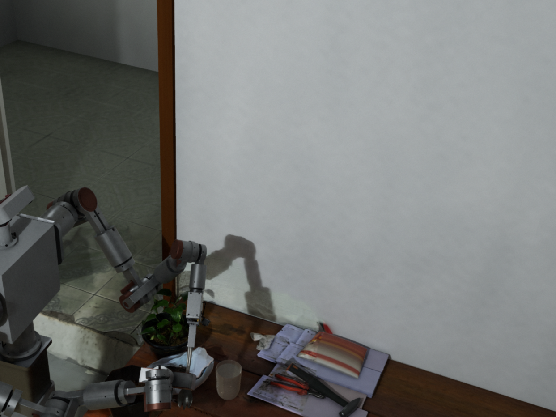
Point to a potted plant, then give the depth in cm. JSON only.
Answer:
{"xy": [174, 329], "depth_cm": 272.8}

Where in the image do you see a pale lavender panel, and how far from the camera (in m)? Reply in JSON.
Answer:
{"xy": [365, 381], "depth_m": 2.731}

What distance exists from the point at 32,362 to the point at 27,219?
46.4 cm

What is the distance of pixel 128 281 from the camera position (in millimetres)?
2664

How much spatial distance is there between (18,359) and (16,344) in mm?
49

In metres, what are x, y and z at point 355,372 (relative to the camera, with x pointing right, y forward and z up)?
(0.287, 2.751, -0.606)

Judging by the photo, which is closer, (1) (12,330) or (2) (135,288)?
(1) (12,330)

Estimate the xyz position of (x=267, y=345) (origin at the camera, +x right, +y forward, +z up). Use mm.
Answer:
(-40, 2852, -527)

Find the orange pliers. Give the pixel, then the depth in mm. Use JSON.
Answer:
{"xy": [298, 384], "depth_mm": 2695}

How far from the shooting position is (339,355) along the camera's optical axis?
9.162 feet

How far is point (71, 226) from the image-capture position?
2.52 meters

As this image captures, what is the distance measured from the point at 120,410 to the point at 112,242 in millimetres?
568

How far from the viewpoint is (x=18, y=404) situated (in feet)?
6.63

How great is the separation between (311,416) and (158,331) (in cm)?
65.1

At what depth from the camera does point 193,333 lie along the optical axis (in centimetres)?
241.0

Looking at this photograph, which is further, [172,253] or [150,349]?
[150,349]

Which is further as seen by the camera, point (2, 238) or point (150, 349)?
point (150, 349)

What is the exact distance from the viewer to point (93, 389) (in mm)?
2032

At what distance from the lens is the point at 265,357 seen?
9.243 ft

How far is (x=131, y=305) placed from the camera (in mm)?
2600
